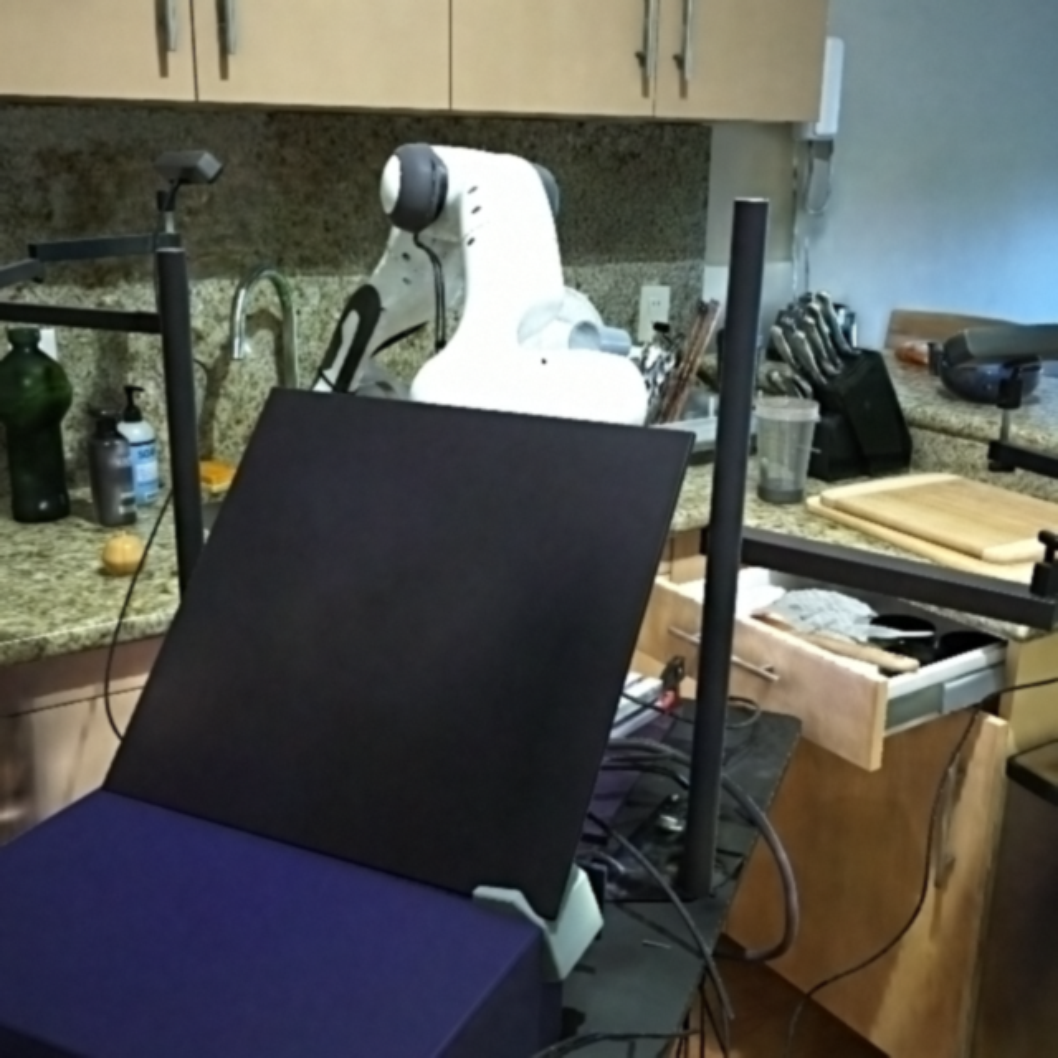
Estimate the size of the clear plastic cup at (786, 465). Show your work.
Actual span ≈ 17.8 cm
Endpoints: (786, 396), (786, 504)
Span in pixels = 504 - 396 = 108 px
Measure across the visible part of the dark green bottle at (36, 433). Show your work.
Actual span ≈ 25.6 cm
Endpoints: (36, 347), (36, 524)
Span in pixels = 524 - 347 = 177 px
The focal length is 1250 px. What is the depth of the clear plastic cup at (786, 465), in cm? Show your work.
Distance from the camera = focal length * actual span / span in pixels = 1250 * 17.8 / 108 = 206.0 cm
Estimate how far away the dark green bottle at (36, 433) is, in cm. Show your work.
Distance from the camera = focal length * actual span / span in pixels = 1250 * 25.6 / 177 = 180.8 cm
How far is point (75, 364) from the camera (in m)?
1.971
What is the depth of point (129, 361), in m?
2.017
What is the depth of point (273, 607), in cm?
108.8
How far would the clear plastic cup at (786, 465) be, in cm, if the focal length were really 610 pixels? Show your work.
Distance from the camera = focal length * actual span / span in pixels = 610 * 17.8 / 108 = 100.5 cm
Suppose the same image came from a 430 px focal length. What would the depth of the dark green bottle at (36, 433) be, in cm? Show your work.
Distance from the camera = focal length * actual span / span in pixels = 430 * 25.6 / 177 = 62.2 cm
